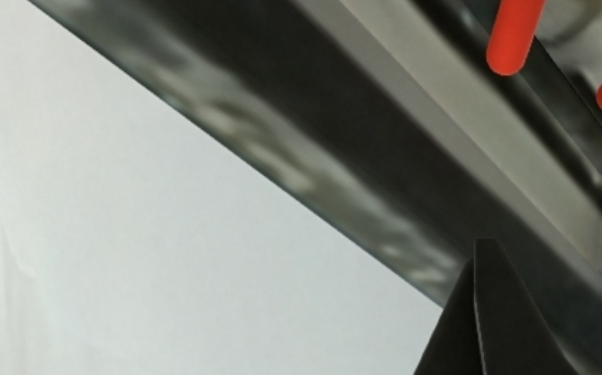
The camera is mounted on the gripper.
What's the range from the camera to pixel 495,287?
approx. 9.7 centimeters

Is pixel 532,333 nearer the camera than pixel 510,14, or is it the reverse?
pixel 532,333

In this photo, does pixel 520,307 lie less than 20 centimeters from the point the shot was taken from?
yes

